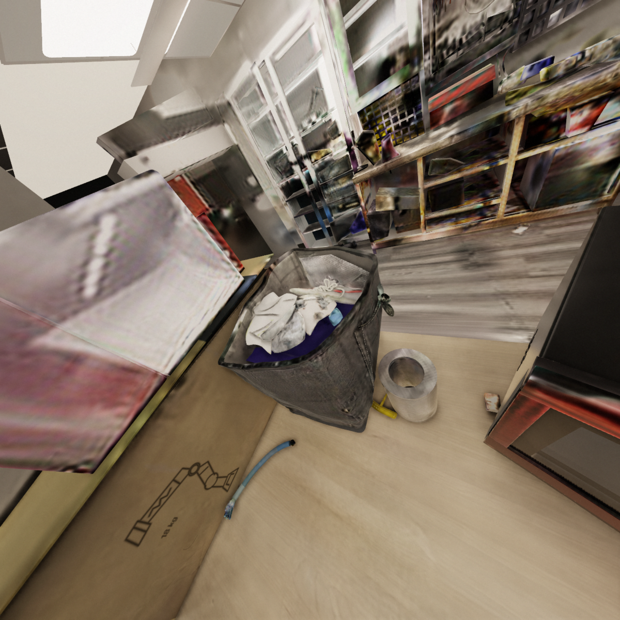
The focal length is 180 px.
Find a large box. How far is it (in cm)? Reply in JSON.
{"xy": [143, 271], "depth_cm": 32.8}
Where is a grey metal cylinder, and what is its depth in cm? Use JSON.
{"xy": [424, 380], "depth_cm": 33.4}
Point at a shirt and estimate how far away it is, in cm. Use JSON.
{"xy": [266, 332], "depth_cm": 40.4}
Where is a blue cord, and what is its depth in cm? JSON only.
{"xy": [228, 511], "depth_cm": 44.9}
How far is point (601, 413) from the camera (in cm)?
15.0
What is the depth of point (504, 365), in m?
0.418
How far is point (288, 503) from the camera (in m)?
0.425
